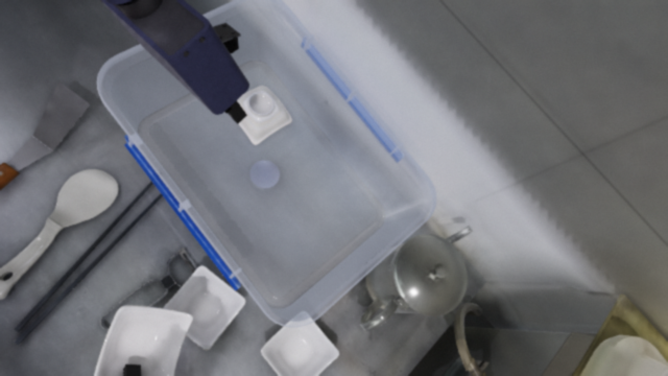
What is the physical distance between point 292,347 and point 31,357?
1.091 ft

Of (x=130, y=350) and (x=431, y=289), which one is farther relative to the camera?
(x=431, y=289)

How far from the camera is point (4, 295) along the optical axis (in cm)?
51.3

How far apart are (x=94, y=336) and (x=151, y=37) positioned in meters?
0.42

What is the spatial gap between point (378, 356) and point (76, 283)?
441 mm

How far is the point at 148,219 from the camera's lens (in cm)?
59.5

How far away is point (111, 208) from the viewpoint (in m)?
0.59

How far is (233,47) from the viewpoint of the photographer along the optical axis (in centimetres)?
43.1

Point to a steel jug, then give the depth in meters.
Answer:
(395, 284), 0.535 meters

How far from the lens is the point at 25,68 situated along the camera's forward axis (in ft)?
2.01

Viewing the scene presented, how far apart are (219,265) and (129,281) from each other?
0.16 meters

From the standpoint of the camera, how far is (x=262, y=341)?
58.7 centimetres

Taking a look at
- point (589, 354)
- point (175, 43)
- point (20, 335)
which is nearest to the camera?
point (175, 43)

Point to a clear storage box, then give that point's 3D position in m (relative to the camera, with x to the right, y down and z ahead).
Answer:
(283, 197), at (-0.081, 0.016, 0.651)

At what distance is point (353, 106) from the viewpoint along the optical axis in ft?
2.03

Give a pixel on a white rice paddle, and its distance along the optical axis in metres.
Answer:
(84, 188), 0.576 metres

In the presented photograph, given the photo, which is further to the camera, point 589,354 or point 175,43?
point 589,354

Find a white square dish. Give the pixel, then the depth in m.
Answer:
[130,344], 0.457 m

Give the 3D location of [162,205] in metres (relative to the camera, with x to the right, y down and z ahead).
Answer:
(-0.257, 0.026, 0.605)

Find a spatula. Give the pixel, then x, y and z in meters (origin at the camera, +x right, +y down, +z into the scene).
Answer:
(55,124), at (-0.399, -0.091, 0.581)

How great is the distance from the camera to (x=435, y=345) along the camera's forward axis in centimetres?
75.5

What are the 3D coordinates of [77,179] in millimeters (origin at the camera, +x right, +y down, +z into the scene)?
(-365, -13, 577)
